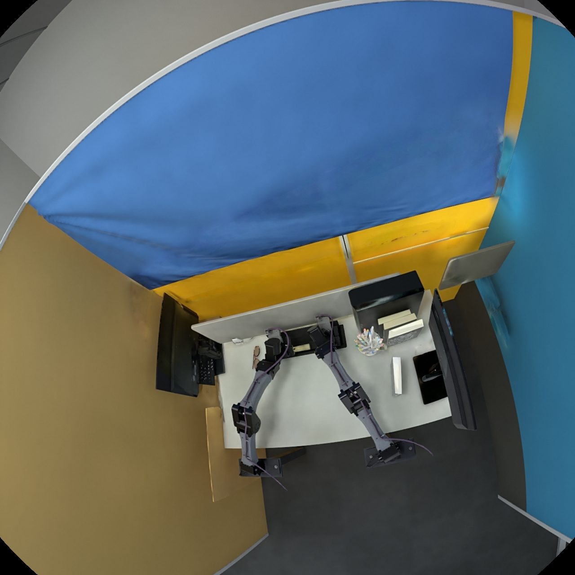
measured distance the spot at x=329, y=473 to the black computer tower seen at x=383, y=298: 1.437 m.
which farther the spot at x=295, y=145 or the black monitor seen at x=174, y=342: The black monitor seen at x=174, y=342.
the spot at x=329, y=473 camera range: 1.545 m.
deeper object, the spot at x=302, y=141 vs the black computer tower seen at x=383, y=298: The black computer tower seen at x=383, y=298.
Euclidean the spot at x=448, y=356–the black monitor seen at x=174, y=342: 1.184 m.
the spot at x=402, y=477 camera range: 1.364 m.
